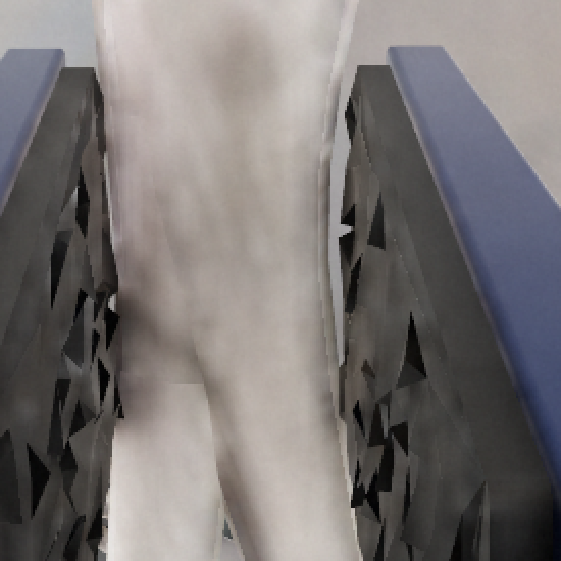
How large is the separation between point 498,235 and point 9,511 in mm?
24

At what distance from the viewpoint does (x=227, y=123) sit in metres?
0.08

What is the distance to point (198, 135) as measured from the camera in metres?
0.08

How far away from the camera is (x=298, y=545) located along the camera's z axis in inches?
3.81

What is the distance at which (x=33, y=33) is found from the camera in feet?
0.54

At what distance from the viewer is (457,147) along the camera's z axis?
6.9cm

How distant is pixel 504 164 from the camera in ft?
0.22

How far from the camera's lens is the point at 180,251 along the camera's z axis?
8.6 cm

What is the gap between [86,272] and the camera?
0.244ft

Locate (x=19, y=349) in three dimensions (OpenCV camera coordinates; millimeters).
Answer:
(-10, 3, 52)

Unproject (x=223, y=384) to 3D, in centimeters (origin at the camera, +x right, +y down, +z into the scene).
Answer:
(-0.4, 0.7, 9.1)

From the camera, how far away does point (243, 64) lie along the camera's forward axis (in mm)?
80

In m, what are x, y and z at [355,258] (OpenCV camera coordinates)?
(0.004, -0.001, 0.080)
